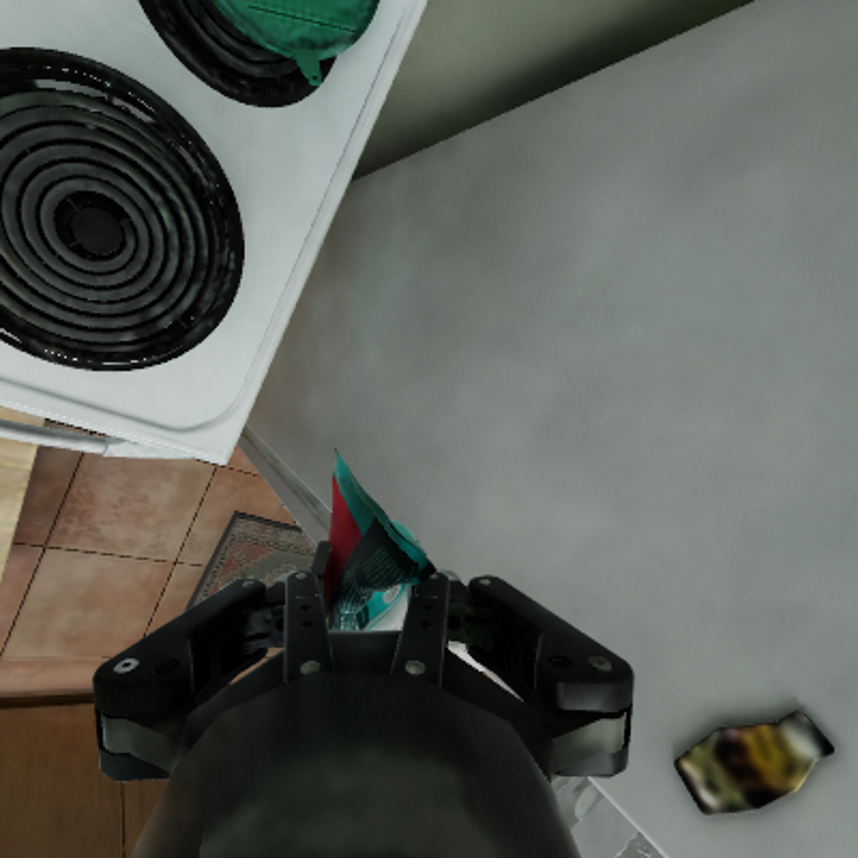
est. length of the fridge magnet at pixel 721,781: 8.5 cm
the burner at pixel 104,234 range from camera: 36.6 cm
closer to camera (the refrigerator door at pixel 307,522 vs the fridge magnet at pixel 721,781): The fridge magnet
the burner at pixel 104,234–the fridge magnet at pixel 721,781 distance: 59.3 cm
